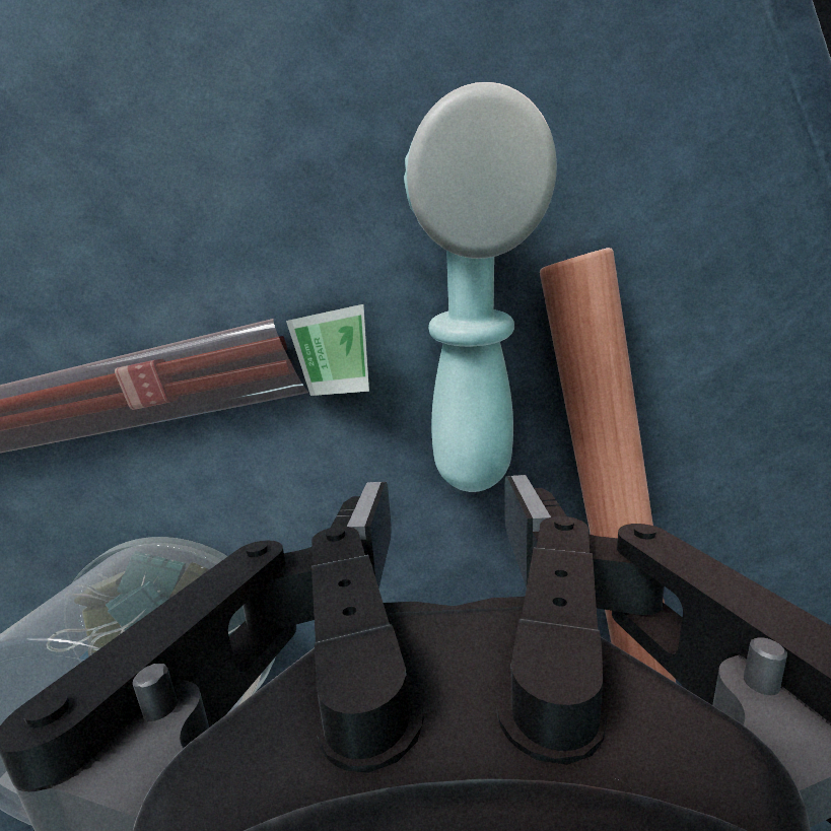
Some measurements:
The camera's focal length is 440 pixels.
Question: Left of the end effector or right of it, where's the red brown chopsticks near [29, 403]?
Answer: left

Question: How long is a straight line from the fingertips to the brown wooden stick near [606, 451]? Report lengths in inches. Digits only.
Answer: 2.5

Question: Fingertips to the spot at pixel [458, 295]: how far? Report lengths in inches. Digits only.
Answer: 2.8

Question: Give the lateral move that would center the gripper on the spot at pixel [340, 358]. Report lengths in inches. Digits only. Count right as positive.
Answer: -1.6

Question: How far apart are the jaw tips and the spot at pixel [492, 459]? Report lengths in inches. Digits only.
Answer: 1.0

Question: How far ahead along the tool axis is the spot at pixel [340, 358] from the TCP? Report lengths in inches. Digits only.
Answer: 1.2

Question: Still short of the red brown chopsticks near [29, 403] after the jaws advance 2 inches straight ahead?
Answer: nope

